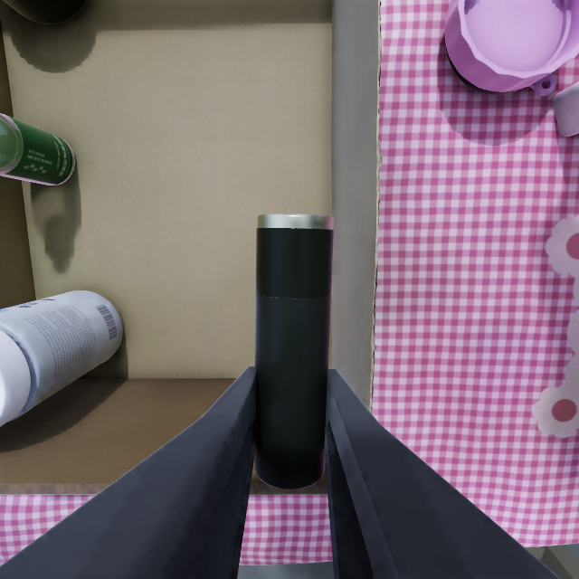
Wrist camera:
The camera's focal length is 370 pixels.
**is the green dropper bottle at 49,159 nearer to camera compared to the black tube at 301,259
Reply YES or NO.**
NO

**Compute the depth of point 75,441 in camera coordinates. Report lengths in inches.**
around 7.0 in

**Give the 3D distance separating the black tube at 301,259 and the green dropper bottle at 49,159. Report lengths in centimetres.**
around 18.9 cm

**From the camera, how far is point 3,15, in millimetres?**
around 221 mm

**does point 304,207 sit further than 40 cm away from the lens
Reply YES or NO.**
NO

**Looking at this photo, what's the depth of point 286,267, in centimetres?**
around 9.3 cm

